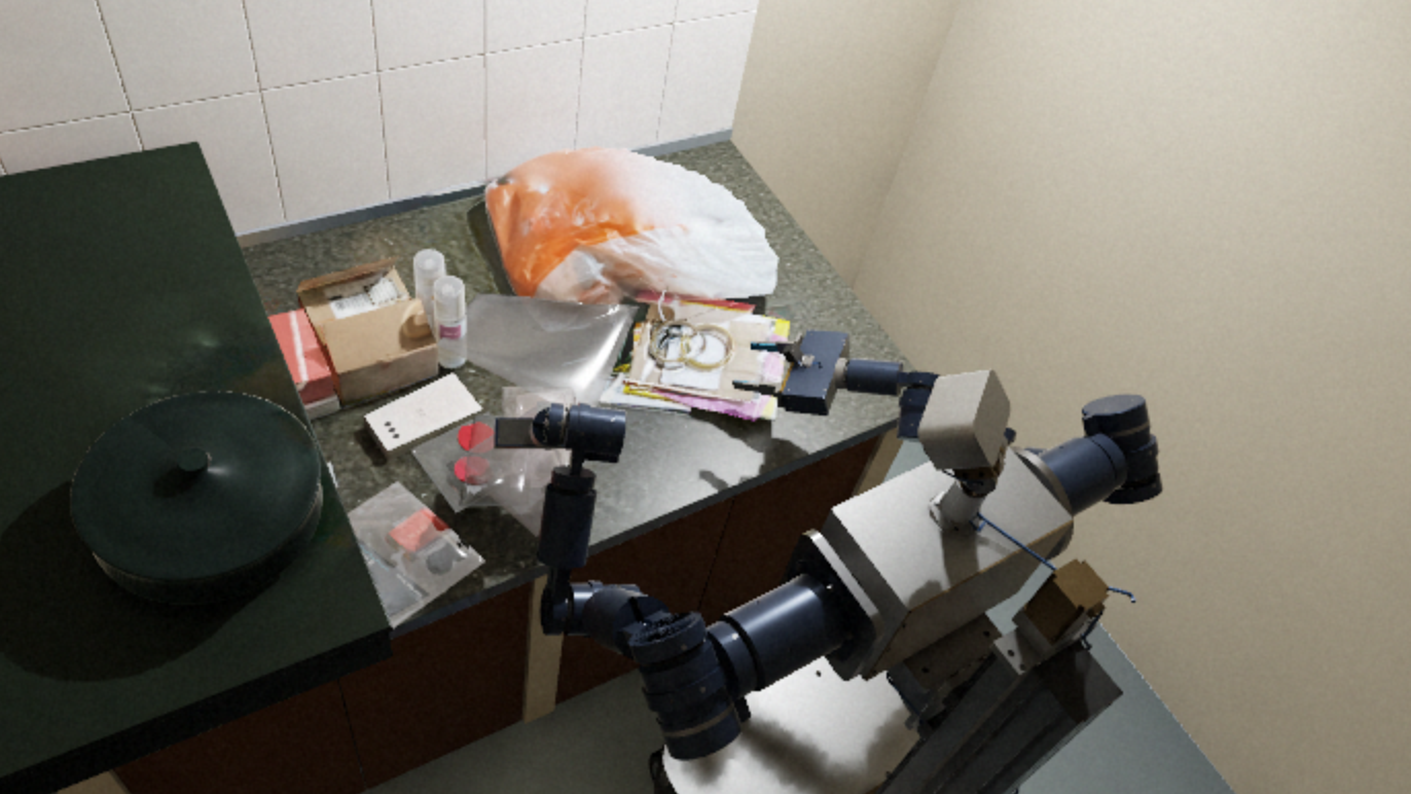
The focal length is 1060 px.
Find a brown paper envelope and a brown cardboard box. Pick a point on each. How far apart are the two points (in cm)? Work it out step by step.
Brown paper envelope: pixel (745, 367), depth ≈ 197.3 cm
Brown cardboard box: pixel (383, 336), depth ≈ 179.2 cm
Gap in the image plane ≈ 61.9 cm
Depth gap = 197.3 − 179.2 = 18.1 cm
Total distance = √(gap in the image plane² + depth gap²) = √(61.9² + 18.1²) = 64.5 cm
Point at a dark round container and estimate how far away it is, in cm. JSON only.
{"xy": [145, 480], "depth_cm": 127.8}
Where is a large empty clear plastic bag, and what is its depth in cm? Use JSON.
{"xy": [546, 342], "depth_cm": 191.2}
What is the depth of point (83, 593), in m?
1.27
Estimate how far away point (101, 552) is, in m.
1.23
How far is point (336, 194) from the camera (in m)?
2.03
